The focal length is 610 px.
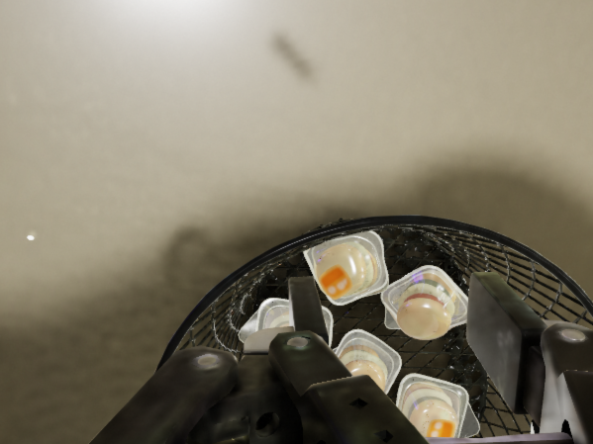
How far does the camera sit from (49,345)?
12.25 inches

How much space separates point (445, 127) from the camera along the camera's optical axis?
0.29 m

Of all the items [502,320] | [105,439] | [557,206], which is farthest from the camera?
[557,206]

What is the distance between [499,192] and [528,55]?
6.6 cm

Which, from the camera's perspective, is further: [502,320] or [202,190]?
[202,190]

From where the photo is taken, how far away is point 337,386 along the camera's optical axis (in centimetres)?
10.2

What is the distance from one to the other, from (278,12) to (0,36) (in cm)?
12.8

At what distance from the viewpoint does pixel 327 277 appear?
27.6 centimetres

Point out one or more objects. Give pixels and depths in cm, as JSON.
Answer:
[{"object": "black mesh basket", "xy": [412, 224], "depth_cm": 19.0}, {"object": "packaged snack", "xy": [419, 308], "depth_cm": 27.7}]

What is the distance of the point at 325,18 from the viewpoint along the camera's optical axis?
0.919 feet

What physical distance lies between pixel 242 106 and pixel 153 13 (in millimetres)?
58

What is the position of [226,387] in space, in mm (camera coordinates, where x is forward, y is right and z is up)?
(115, -13, -31)

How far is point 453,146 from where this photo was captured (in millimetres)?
295

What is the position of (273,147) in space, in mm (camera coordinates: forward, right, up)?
(293, -11, 36)

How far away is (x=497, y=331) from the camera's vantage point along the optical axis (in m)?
0.15

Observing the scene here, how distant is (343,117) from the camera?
0.29 meters

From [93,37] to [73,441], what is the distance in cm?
21.0
